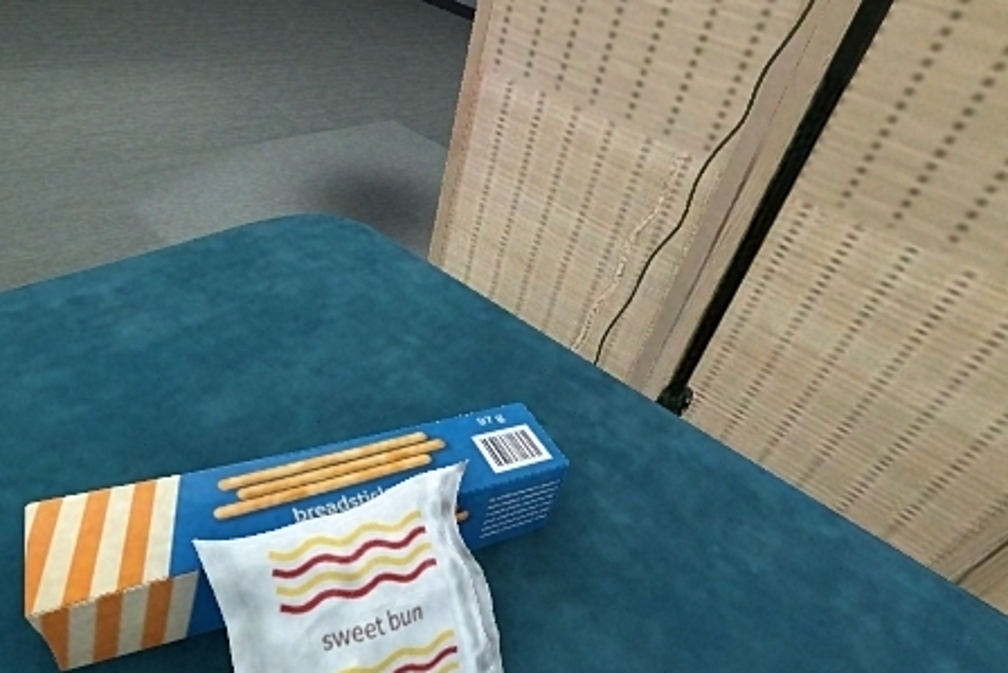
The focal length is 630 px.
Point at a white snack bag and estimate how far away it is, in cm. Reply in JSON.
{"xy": [410, 626], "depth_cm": 22.1}
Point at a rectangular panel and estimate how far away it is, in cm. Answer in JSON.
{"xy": [880, 1], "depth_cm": 47.5}
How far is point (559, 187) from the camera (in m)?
0.980
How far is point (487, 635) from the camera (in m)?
0.248
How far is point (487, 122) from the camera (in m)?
1.017
